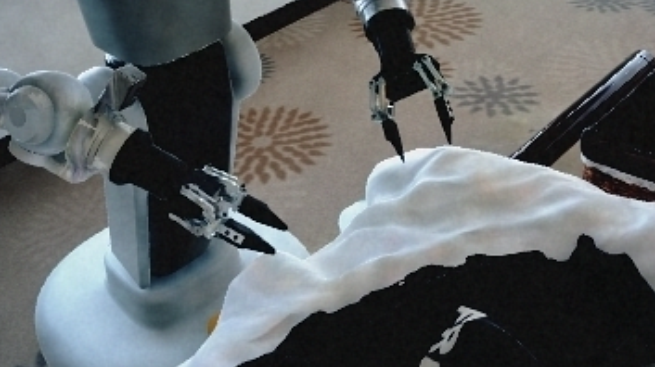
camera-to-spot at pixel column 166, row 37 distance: 870 mm
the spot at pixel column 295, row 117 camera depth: 2421 mm
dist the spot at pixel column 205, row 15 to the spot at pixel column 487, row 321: 514 mm
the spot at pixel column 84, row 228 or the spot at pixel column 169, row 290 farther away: the spot at pixel column 84, row 228
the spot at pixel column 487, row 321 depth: 775 mm
